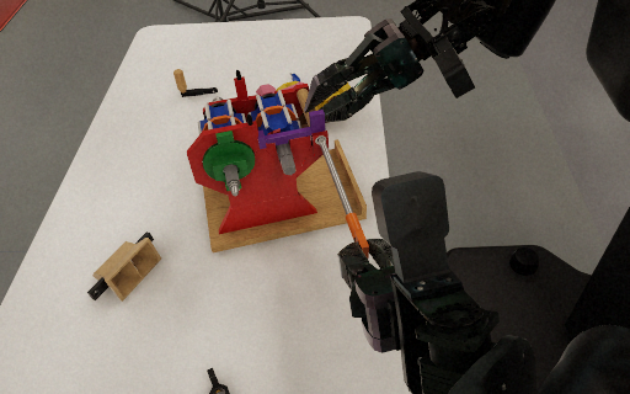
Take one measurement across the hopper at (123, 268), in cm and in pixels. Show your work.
True size ≈ 6.2 cm
Opposite edges: (110, 255), (138, 283)
Size in the image = √((138 - 110)² + (283 - 255)²) = 40 px
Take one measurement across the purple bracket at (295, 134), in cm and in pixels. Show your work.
True size ≈ 7.7 cm
Opposite edges: (275, 145), (324, 119)
Size in the image = √((324 - 275)² + (145 - 119)²) = 55 px
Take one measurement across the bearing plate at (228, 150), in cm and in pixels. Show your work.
True size ≈ 7.1 cm
Opposite edges: (203, 164), (254, 158)
Size in the image = √((254 - 203)² + (164 - 158)²) = 51 px
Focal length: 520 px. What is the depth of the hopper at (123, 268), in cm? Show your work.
Distance from the camera = focal length · true size / size in the image = 520 · 6.2 / 40 = 80.6 cm
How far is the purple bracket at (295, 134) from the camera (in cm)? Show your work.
Distance from the camera = focal length · true size / size in the image = 520 · 7.7 / 55 = 72.8 cm
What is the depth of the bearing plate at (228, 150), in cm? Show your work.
Distance from the camera = focal length · true size / size in the image = 520 · 7.1 / 51 = 72.4 cm
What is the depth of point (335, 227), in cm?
84.4
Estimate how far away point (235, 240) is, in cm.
81.8
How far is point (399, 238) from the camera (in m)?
0.375
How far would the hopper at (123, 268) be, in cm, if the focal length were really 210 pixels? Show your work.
Distance from the camera = focal length · true size / size in the image = 210 · 6.2 / 40 = 32.5 cm
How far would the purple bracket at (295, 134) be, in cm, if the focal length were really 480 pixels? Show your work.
Distance from the camera = focal length · true size / size in the image = 480 · 7.7 / 55 = 67.2 cm
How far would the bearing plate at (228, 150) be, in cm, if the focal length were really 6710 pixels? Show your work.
Distance from the camera = focal length · true size / size in the image = 6710 · 7.1 / 51 = 934.1 cm
